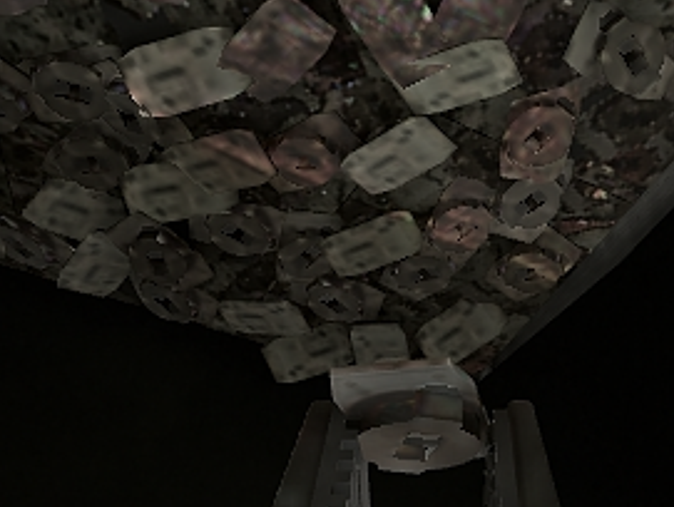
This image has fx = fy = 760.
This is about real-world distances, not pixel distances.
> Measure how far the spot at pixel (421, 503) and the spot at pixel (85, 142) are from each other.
~17.4 cm
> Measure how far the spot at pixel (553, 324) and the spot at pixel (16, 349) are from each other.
~23.6 cm
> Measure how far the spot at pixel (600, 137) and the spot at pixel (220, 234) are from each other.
~11.4 cm
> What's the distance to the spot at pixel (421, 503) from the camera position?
~28.7 cm
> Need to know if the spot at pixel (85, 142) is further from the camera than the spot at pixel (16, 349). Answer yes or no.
no
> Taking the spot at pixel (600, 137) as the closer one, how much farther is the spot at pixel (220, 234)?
~3.3 cm
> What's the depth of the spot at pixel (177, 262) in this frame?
~23.4 cm
